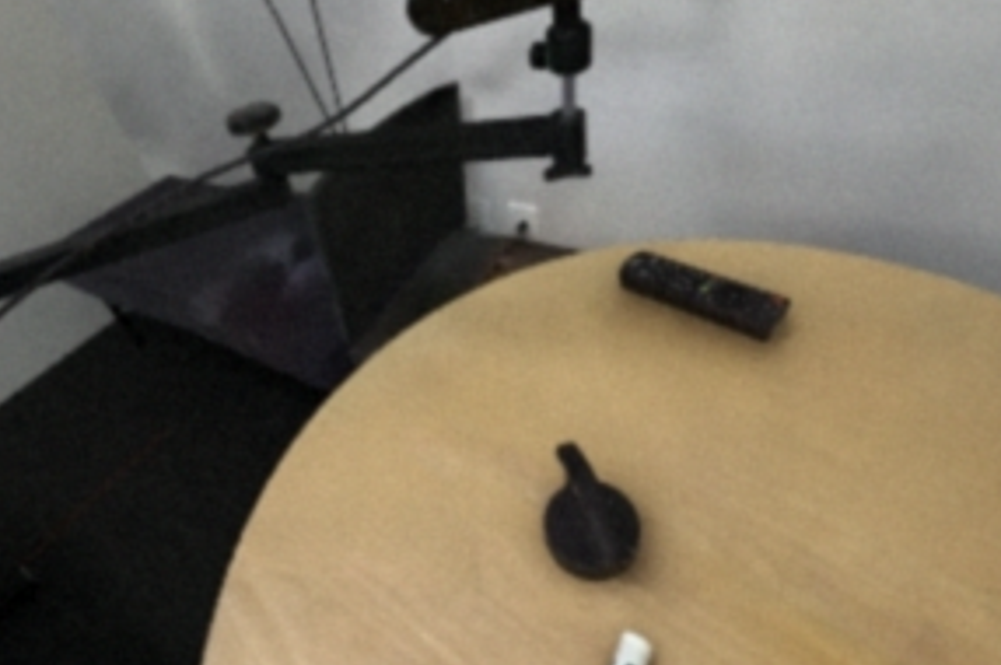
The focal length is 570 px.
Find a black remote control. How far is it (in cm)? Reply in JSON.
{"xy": [652, 285], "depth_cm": 57.3}
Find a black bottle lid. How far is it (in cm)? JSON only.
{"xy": [589, 554], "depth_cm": 39.2}
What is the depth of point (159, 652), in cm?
110.6
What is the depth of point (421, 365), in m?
0.582
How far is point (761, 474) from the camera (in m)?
0.435
